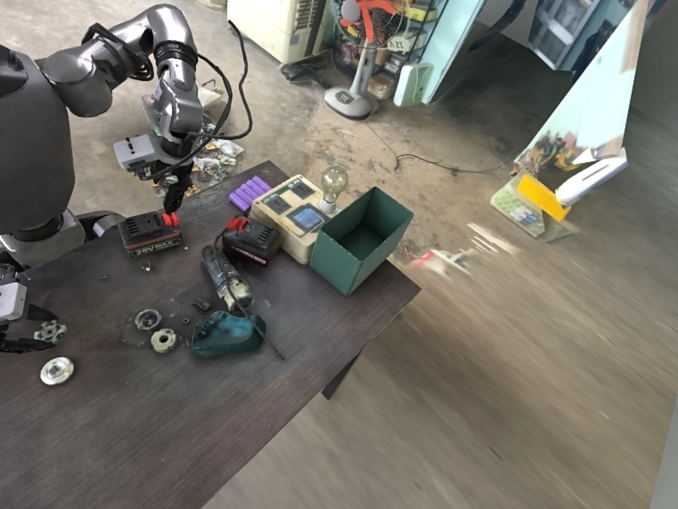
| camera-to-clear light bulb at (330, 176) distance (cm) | 76.9 |
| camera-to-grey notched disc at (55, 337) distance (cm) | 59.6 |
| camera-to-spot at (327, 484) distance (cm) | 123.1 |
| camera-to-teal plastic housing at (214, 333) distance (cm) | 65.0 |
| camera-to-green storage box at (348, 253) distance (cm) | 70.0 |
